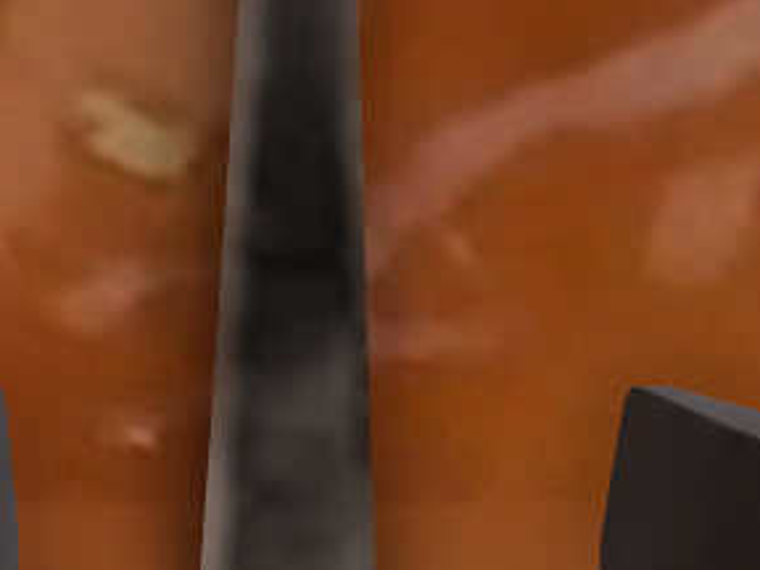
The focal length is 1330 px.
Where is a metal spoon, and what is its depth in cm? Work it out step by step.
Position in the image: (283, 452)
Opposite edges: (211, 406), (369, 406)
Apparent size = 369 - 211 = 158 px
Physical size ≈ 1.2 cm
Depth = focal length * physical size / apparent size = 1330 * 1.2 / 158 = 10.1 cm
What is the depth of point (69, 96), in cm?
10.4
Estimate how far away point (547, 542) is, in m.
0.116
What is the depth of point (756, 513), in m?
0.066
